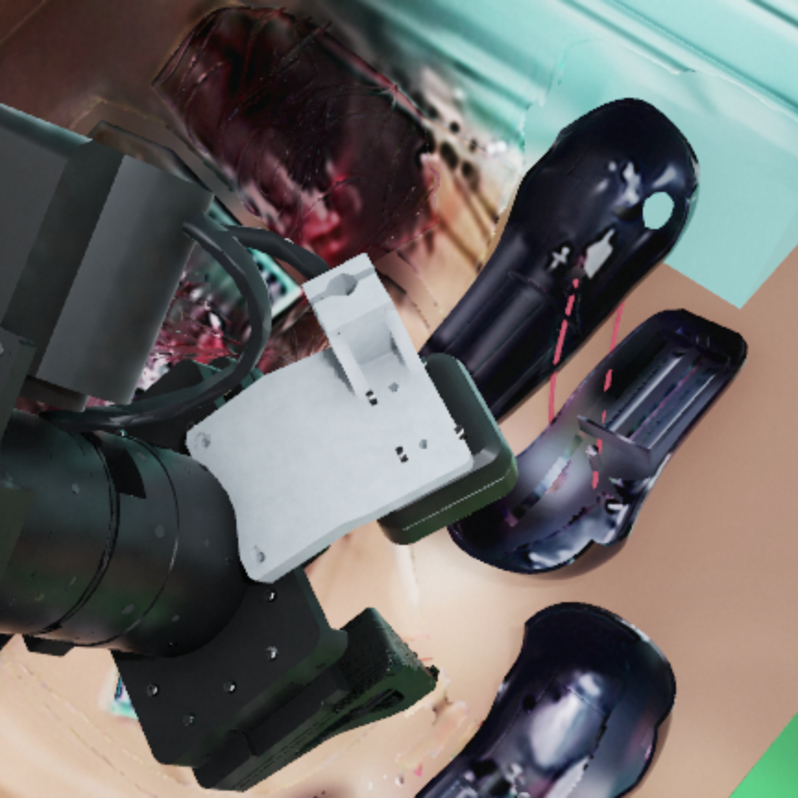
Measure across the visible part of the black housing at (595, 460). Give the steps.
Actual span ≈ 13.4 cm
Endpoints: (507, 572), (706, 319)
Apparent span = √((706 - 507)² + (572 - 319)²) = 322 px
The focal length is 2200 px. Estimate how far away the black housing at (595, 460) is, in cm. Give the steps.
Distance = focal length · actual span / apparent span = 2200 · 13.4 / 322 = 91.6 cm
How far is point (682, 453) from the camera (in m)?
0.872
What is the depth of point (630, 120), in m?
0.898
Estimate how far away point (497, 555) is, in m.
0.845
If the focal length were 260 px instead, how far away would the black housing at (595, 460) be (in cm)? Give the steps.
Distance = focal length · actual span / apparent span = 260 · 13.4 / 322 = 10.8 cm
